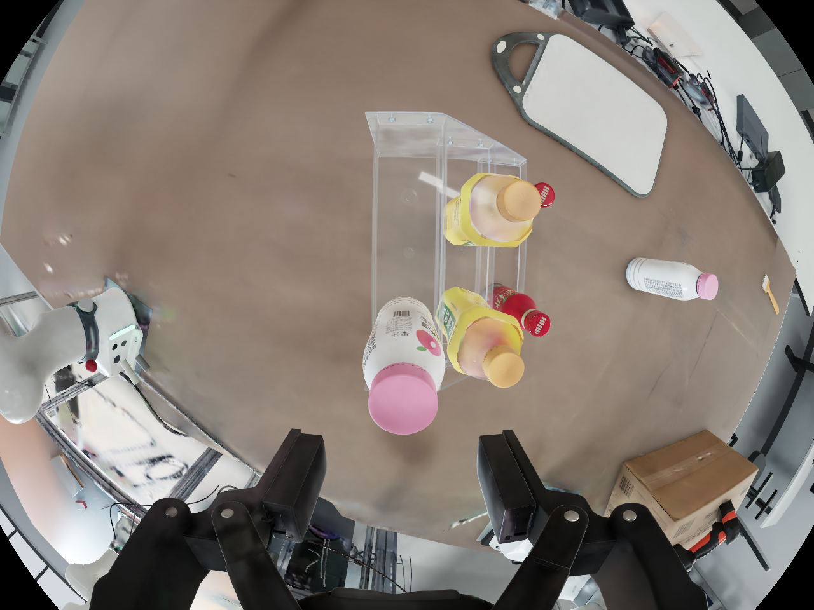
From the jaws, how far left or right is the spot at (435,423)?
1: right by 56 mm 2: left by 56 mm
1
If I want the fingers aimed exactly at the spot at (326,216), how do I shift them without going forward?
1: left by 127 mm, down by 137 mm 2: left by 127 mm, up by 137 mm 3: right by 127 mm, down by 137 mm 4: right by 127 mm, up by 137 mm
2
How far apart sideways are the gripper tips and the spot at (472,319), and in what direction?
1: left by 57 mm 2: right by 57 mm
2
How far is the spot at (472,319) in front of your fingers, counting only the direction they point?
1: 240 mm 2: 133 mm
2
How far does the TCP still need to travel forward to reach the level of the spot at (326,216)?
1: 263 mm 2: 382 mm 3: 556 mm
2
